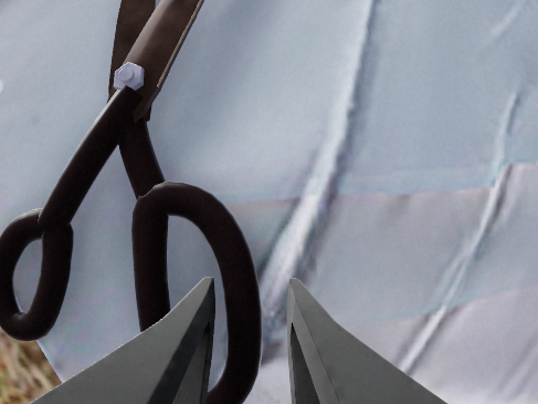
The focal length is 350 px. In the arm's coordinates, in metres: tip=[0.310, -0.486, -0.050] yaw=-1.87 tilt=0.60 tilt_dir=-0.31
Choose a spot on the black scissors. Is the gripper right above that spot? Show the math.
Black scissors: pixel (138, 48)
Spot straight below the gripper: (251, 289)
Error right in the picture ≈ -0.048 m
Error up in the picture ≈ 0.091 m
Picture right, in the arm's axes = (cos(yaw), sin(yaw)) = (cos(-1.87), sin(-1.87)) = (-0.295, -0.956)
Picture up, in the arm's axes = (-sin(yaw), cos(yaw)) = (0.956, -0.295)
Move = error right × picture right + error up × picture up = -0.048 × (-0.295, -0.956) + 0.091 × (0.956, -0.295) = (0.101, 0.019) m
Target = tip + move = (0.310, -0.486) + (0.101, 0.019) = (0.411, -0.467) m
Distance to move = √(0.101² + 0.019²) = 0.103 m
Lined up (within 0.02 m)? 0.103 ≥ 0.02, so no
